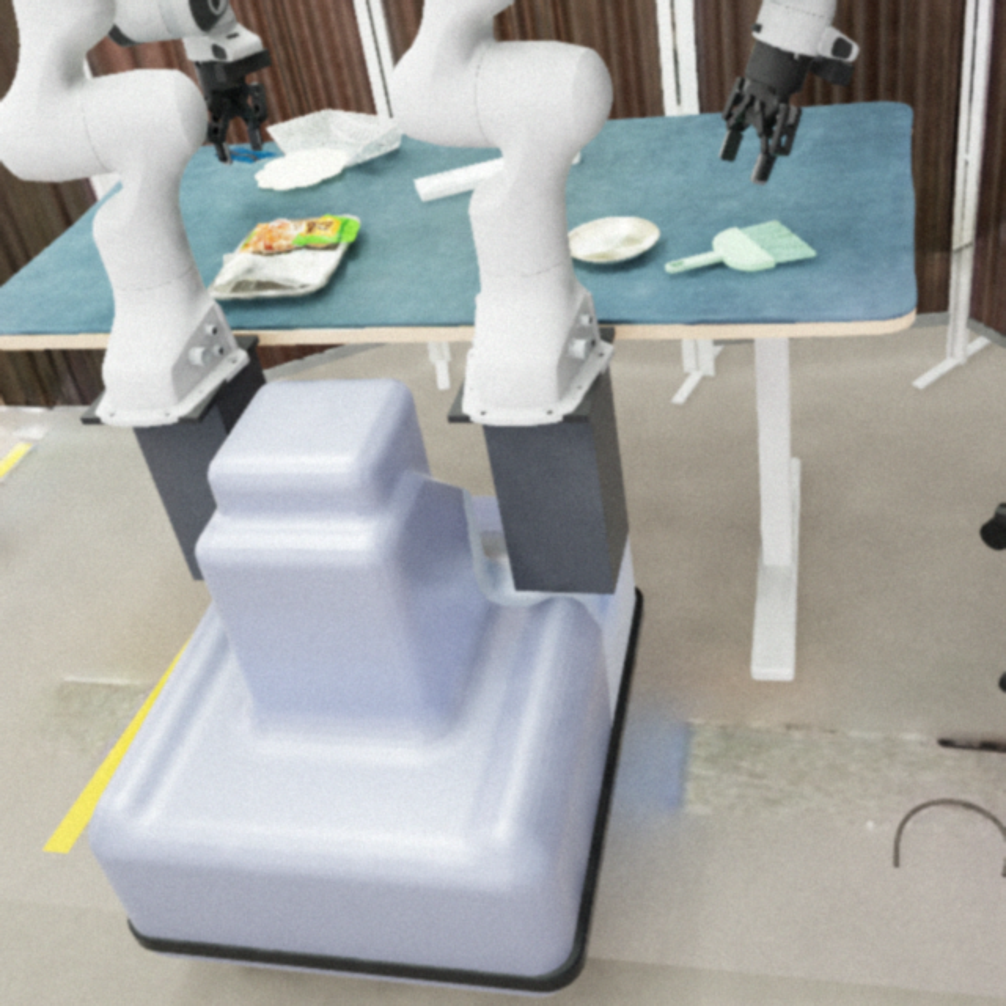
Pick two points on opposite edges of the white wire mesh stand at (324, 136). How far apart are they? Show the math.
Physical size ≈ 24.3 cm
Edges: (267, 129), (399, 146)
Apparent size = √((399 − 267)² + (146 − 129)²) = 133 px
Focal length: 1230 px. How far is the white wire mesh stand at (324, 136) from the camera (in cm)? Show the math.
Distance = focal length × physical size ÷ apparent size = 1230 × 24.3 ÷ 133 = 224.7 cm
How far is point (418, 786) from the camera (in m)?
1.49
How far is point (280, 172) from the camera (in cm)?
220.5
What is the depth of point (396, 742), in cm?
153.6
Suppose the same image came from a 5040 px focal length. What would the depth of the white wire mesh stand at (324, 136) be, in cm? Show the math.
Distance = focal length × physical size ÷ apparent size = 5040 × 24.3 ÷ 133 = 920.8 cm
